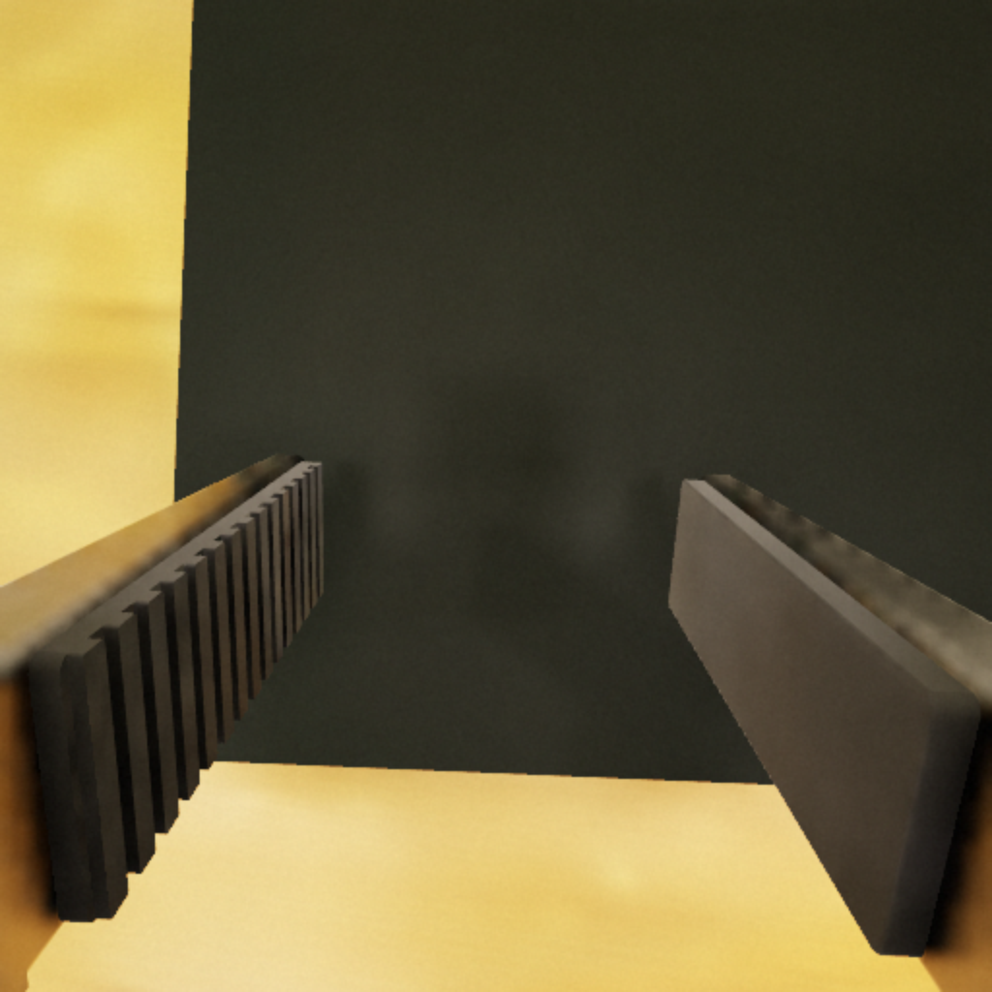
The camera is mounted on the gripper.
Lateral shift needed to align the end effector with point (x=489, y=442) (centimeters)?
left: 0.2 cm
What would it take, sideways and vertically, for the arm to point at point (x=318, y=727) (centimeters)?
left: 3.9 cm, down: 5.3 cm
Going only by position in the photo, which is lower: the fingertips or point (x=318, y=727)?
point (x=318, y=727)
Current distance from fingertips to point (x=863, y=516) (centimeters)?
about 8.7 cm
